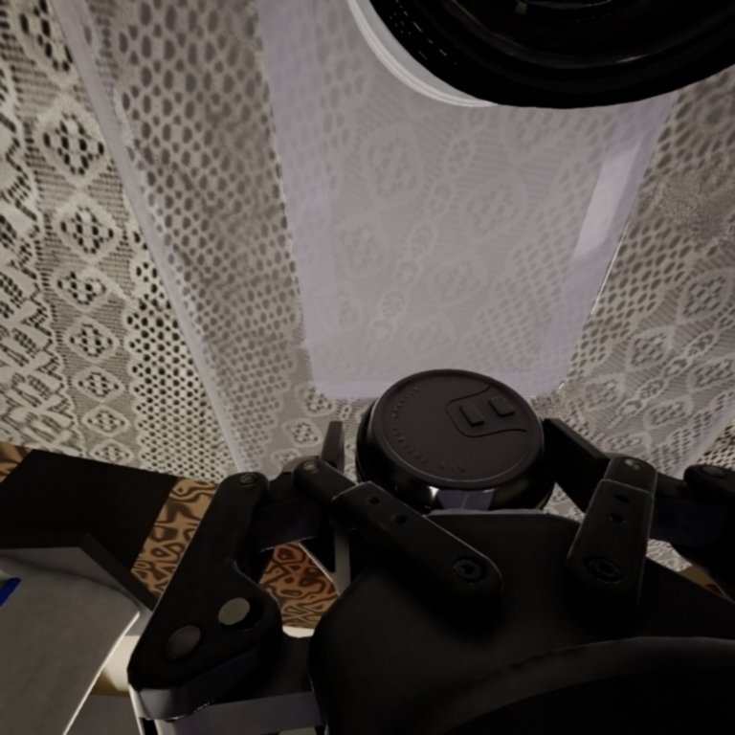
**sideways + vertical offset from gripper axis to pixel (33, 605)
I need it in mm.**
left 296 millimetres, then down 182 millimetres

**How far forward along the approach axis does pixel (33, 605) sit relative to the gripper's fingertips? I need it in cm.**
6.1 centimetres

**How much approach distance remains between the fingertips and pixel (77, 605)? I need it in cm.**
7.4 centimetres

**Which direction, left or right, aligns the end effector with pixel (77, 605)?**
left

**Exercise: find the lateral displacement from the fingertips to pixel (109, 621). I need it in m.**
left 0.261 metres

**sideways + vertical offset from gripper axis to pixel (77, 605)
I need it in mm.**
left 275 millimetres, then down 197 millimetres

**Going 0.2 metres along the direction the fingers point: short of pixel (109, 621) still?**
no

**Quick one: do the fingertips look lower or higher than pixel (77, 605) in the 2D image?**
higher

